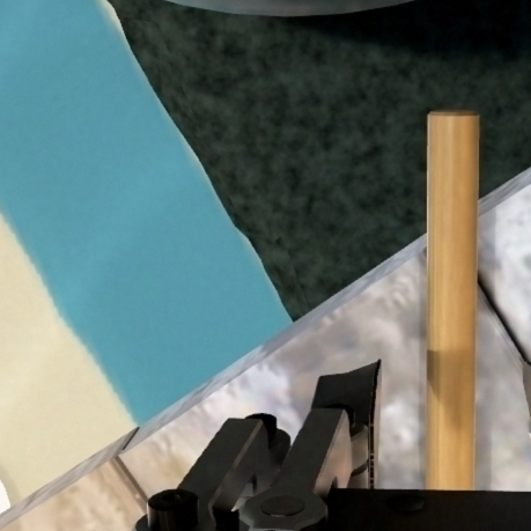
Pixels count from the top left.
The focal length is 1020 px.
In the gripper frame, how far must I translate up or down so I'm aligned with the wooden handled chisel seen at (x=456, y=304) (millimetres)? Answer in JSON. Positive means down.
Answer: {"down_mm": -13}
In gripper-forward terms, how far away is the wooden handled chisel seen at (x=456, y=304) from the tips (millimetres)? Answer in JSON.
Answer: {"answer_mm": 12}
